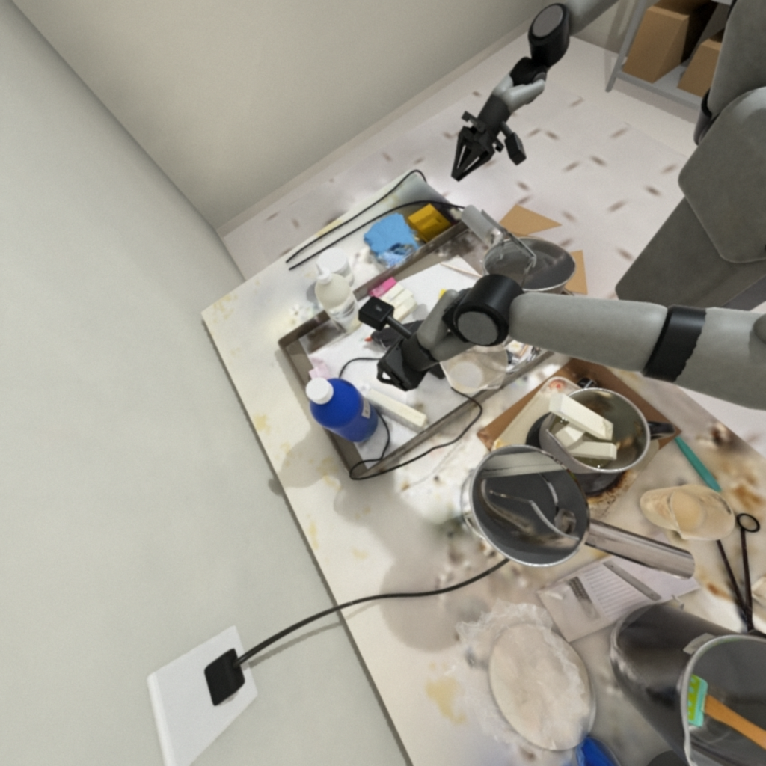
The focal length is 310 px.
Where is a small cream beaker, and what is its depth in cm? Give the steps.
Pixel: (696, 506)
Edges: (687, 484), (687, 539)
Span in the image = 539 - 484 = 55 px
Physical span ≈ 7.9 cm
Depth = focal length * physical span / span in the image = 310 * 7.9 / 55 = 44.5 cm
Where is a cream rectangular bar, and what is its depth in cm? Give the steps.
Pixel: (378, 398)
Edges: (366, 393), (426, 423)
Span in the image = sqrt((426 - 366)^2 + (423 - 393)^2) = 67 px
Physical span ≈ 14.7 cm
Depth = focal length * physical span / span in the image = 310 * 14.7 / 67 = 68.0 cm
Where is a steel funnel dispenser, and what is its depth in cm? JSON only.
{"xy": [512, 516], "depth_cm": 46.7}
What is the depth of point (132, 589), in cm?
30.3
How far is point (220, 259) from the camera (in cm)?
184.5
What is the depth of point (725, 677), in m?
0.442
